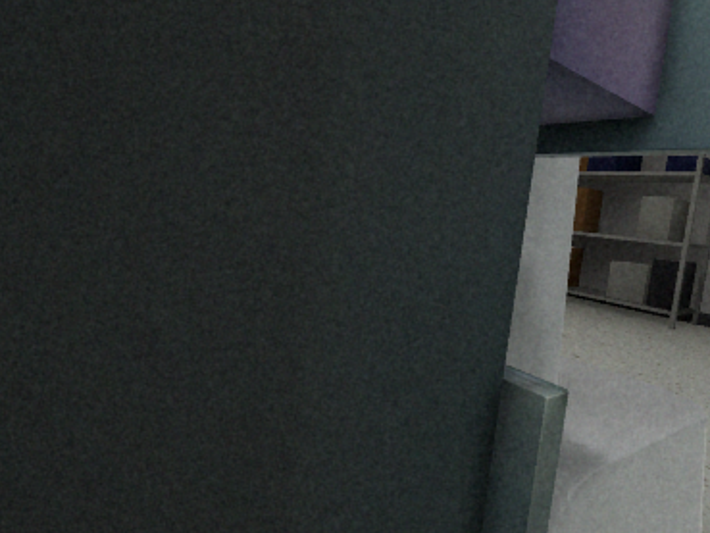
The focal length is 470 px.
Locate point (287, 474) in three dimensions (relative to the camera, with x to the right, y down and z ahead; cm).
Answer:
(-2.1, 6.8, 15.9)

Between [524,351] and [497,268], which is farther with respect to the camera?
[524,351]

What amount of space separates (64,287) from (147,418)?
0.040 m

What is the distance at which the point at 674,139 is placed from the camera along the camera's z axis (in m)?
0.332

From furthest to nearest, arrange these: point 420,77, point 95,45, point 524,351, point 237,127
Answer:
1. point 524,351
2. point 420,77
3. point 237,127
4. point 95,45

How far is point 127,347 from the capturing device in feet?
0.411

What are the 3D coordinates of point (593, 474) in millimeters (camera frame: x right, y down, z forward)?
(265, 229, 497)

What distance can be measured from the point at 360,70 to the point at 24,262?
10.3cm

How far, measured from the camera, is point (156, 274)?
0.414 feet

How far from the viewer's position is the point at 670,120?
33.5 cm

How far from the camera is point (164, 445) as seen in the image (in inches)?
5.30

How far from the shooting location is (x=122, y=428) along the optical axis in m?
0.128

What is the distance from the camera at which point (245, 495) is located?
0.151 meters

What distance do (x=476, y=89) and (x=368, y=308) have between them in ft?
0.311

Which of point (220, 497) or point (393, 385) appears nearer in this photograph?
point (220, 497)

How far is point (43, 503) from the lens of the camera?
0.121 metres

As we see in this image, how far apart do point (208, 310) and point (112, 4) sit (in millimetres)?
76
